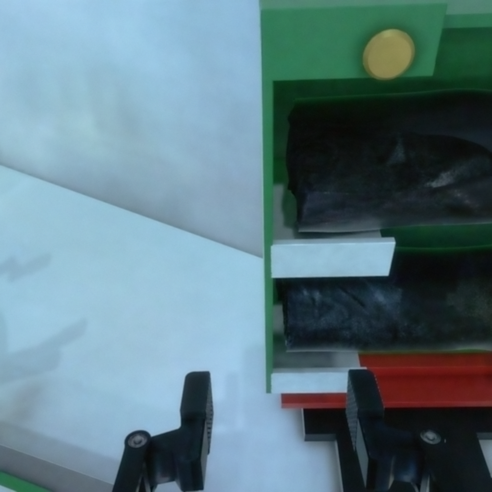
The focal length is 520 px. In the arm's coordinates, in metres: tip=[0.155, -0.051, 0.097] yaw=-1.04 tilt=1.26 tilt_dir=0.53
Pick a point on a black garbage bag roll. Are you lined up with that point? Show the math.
Black garbage bag roll: pixel (403, 146)
Going straight down, the gripper lands: below the image
Gap right in the image ≈ 0.040 m
Gap up in the image ≈ 0.052 m
Image right, in the arm's axes = (cos(yaw), sin(yaw)) = (cos(-1.04), sin(-1.04)) = (0.506, -0.862)
Image up, in the arm's axes = (-sin(yaw), cos(yaw)) = (0.862, 0.506)
Move = gap right * image right + gap up * image up = 0.040 * (0.506, -0.862) + 0.052 * (0.862, 0.506) = (0.065, -0.008) m
Goal = tip + move = (0.155, -0.051) + (0.065, -0.008) = (0.220, -0.059) m
Distance to move = sqrt(0.065^2 + (-0.008)^2) = 0.065 m
Lined up (within 0.02 m)? 0.065 >= 0.02, so no
